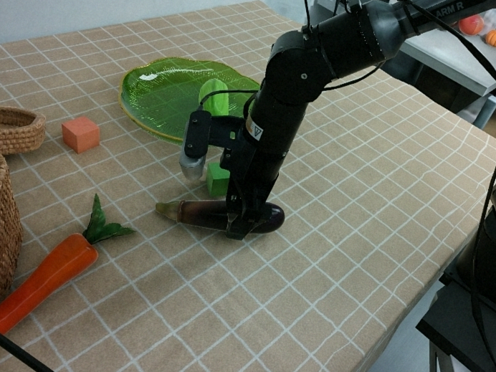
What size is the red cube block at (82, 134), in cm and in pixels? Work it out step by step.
Physical size: about 5.5 cm
Endpoints: (63, 141), (99, 129)
Size in pixels = sqrt((99 - 63)^2 + (141 - 129)^2) = 38 px
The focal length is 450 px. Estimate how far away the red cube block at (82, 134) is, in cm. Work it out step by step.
Depth = focal length * physical size / size in pixels = 450 * 5.5 / 38 = 65.1 cm
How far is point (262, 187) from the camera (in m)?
0.526
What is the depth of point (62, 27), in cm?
89.0
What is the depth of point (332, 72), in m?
0.431
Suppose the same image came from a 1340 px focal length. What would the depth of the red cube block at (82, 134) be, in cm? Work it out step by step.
Depth = focal length * physical size / size in pixels = 1340 * 5.5 / 38 = 193.9 cm
